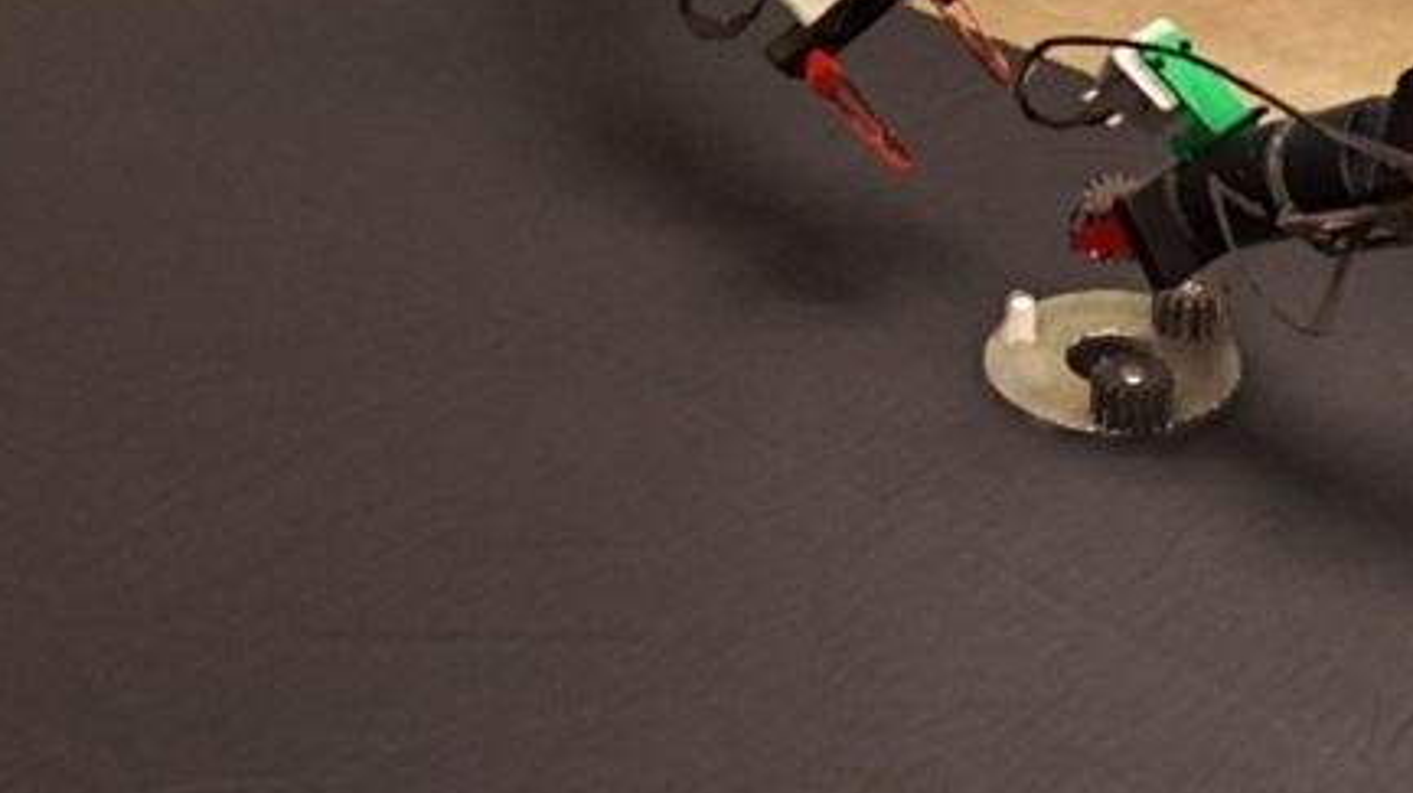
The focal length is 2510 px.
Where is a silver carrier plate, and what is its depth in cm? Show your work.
Pixel: (1026, 347)
Endpoints: (985, 367), (1239, 367)
Size in the image = 1239 - 985 = 254 px
Real size ≈ 13.5 cm
Depth = focal length · real size / size in the image = 2510 · 13.5 / 254 = 133.4 cm
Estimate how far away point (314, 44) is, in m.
1.69
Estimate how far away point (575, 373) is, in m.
1.34
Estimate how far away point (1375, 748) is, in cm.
109.4
